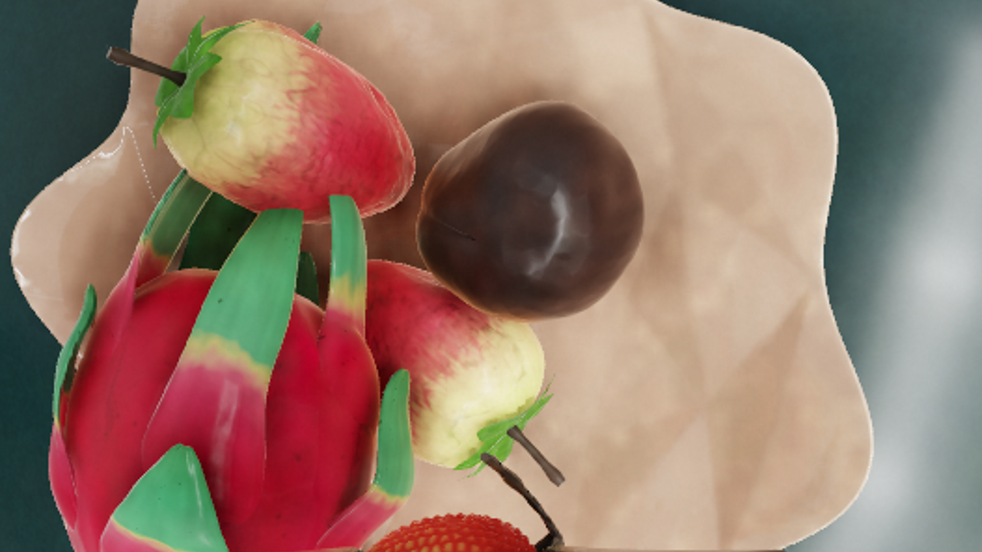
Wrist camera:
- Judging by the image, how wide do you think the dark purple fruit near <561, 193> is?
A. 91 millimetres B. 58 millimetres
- B
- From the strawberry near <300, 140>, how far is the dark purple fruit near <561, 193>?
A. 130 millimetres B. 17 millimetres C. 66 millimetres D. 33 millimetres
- C
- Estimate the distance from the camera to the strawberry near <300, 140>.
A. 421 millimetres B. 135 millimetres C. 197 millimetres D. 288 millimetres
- C
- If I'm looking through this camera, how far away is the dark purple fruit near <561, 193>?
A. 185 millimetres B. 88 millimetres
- A
